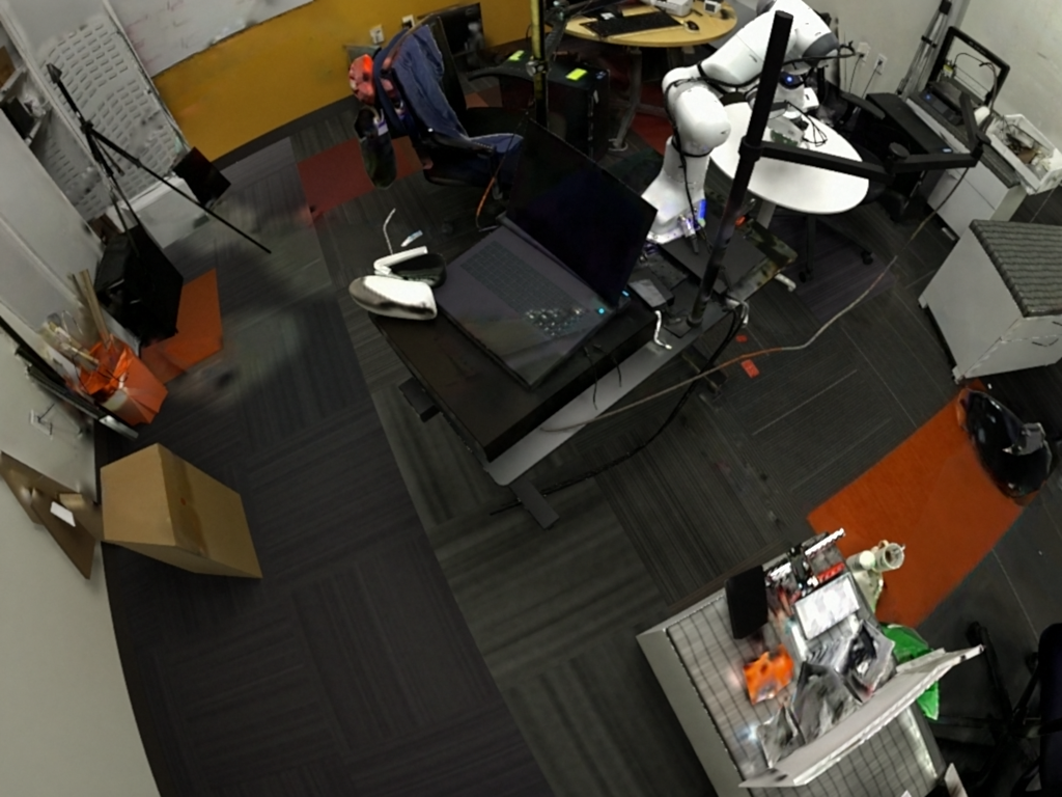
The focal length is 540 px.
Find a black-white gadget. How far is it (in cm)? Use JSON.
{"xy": [398, 290], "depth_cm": 113.6}
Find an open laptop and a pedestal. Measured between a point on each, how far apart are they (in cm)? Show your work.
Open laptop: at (497, 291), depth ≈ 116.6 cm
Pedestal: at (998, 286), depth ≈ 151.1 cm
Difference across the image ≈ 192.8 cm
Depth difference = 151.1 − 116.6 = 34.5 cm
Straight-line distance = √(difference across the image² + depth difference²) = √(192.8² + 34.5²) = 195.9 cm
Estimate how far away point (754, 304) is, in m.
2.132
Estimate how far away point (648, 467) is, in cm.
184.6
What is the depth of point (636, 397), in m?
1.973
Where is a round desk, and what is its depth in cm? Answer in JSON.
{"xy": [723, 23], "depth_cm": 206.0}
